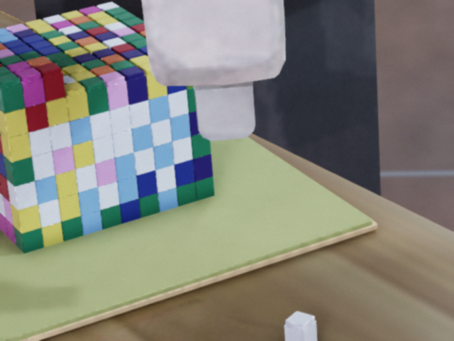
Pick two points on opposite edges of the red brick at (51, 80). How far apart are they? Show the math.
Actual span ≈ 1.3 cm
Edge pixels: (47, 64), (57, 98)
Apparent span = √((57 - 47)² + (98 - 64)²) = 35 px
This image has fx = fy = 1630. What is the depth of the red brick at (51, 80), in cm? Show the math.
Depth = focal length × actual span / apparent span = 1630 × 1.3 / 35 = 60.5 cm
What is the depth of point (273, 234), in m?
0.601
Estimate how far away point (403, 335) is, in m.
0.538
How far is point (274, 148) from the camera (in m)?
0.680
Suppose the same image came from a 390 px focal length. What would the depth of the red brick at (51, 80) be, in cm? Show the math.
Depth = focal length × actual span / apparent span = 390 × 1.3 / 35 = 14.5 cm
